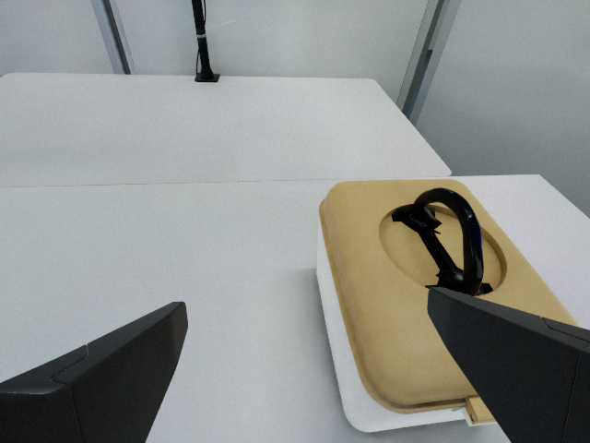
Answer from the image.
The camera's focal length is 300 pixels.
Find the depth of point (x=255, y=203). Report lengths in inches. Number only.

22.4

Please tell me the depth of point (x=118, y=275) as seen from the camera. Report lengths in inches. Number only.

17.3

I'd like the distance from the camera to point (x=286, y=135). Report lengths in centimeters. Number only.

76.0

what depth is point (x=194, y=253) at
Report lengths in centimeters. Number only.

47.7

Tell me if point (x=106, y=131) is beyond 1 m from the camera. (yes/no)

no

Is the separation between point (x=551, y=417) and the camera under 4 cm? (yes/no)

no

